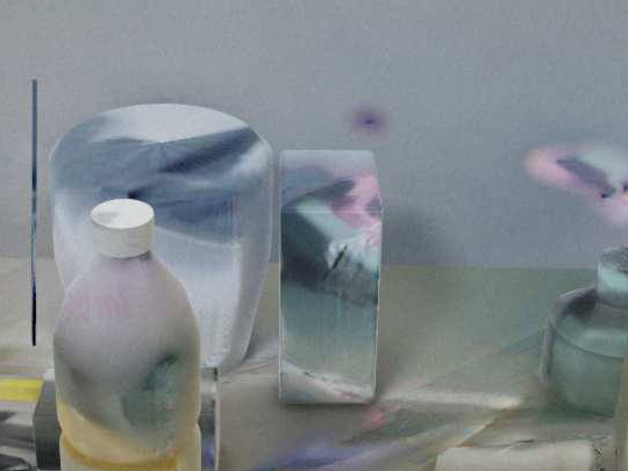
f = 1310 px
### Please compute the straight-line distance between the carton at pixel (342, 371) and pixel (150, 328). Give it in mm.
274 mm

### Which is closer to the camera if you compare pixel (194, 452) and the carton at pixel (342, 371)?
pixel (194, 452)

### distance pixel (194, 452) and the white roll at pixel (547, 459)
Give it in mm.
244 mm

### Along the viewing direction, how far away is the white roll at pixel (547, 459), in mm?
818 mm

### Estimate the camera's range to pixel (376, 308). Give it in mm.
864 mm

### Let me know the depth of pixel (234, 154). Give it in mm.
871 mm

